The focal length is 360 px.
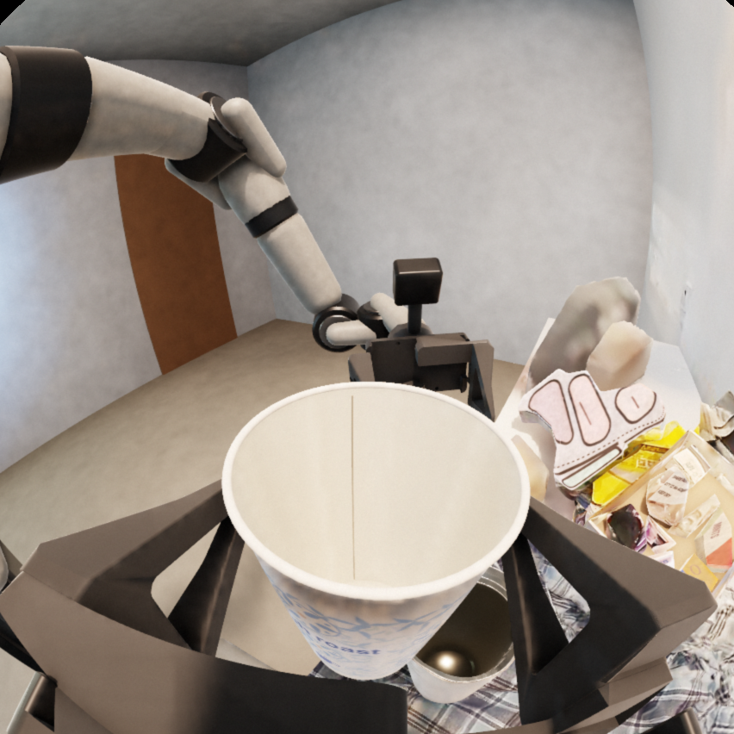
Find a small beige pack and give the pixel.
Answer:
(688, 527)

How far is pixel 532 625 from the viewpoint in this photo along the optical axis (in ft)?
0.247

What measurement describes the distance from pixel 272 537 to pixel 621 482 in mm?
442

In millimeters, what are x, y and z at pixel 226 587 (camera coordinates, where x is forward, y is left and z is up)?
(88, 43, -66)

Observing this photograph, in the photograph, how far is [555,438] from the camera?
1.516 feet

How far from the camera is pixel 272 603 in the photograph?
996 mm

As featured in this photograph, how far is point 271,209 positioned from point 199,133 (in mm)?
121

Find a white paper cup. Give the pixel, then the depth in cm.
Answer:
(382, 462), 15.0 cm

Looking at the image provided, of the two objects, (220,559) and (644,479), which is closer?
(220,559)

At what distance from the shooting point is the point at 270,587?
3.467 feet

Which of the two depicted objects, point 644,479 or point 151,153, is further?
point 644,479

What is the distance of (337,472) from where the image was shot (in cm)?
14.8

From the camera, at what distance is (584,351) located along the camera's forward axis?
2.210 feet

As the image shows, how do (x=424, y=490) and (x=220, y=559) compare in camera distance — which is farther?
(x=424, y=490)

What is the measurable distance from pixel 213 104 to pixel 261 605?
51.48 inches

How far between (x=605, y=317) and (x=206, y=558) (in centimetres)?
90.7

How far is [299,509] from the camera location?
141 mm

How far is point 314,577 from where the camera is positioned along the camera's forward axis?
0.206 feet

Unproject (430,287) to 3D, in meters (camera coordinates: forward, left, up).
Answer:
(0.306, -0.056, 0.071)
